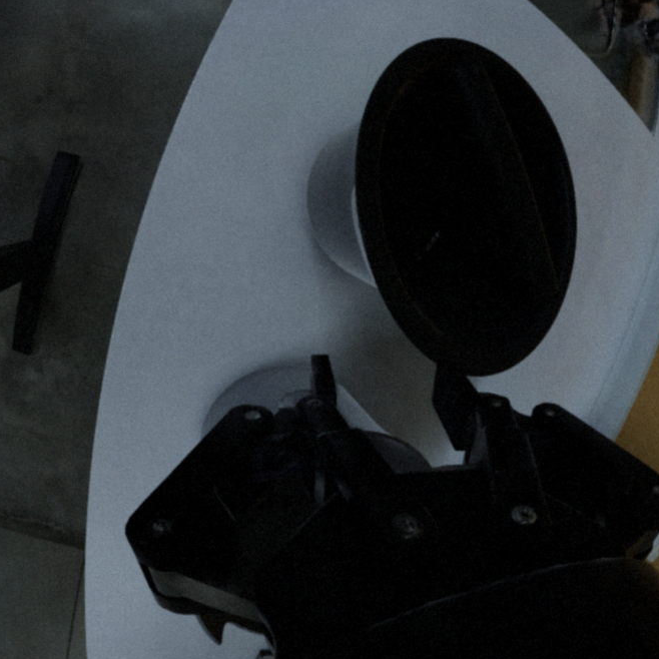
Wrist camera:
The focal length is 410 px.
Input: For alignment with the black bucket at pixel (472, 257), how should the TCP move sideways and vertically in the tool frame? Report lengths in inches. Use a full sentence.
Output: To point right at the black bucket at pixel (472, 257), I need to shift 3.7 in right and 1.3 in up.
Input: For alignment with the spot at (192, 157), how should the TCP move sideways and vertically in the tool frame? Report lengths in inches. Use a full sentence.
Output: To point right at the spot at (192, 157), I need to shift 4.4 in left and 4.2 in up.
Input: For alignment with the spot at (540, 21), how should the TCP move sideways and vertically in the tool frame? Report lengths in inches. Use a full sentence.
Output: To point right at the spot at (540, 21), I need to shift 8.4 in right and 11.6 in up.
Input: For alignment with the spot at (199, 163), how should the TCP move sideways and vertically in the tool frame? Report lengths in inches. Use a full sentence.
Output: To point right at the spot at (199, 163), I need to shift 4.2 in left and 4.0 in up.
Input: What's the approach-axis offset to the black bucket at pixel (472, 257) from the fingertips? Report lengths in inches. Use a full sentence.
Output: In the gripper's forward direction, the gap from the tips to the black bucket at pixel (472, 257) measures 5.4 in.
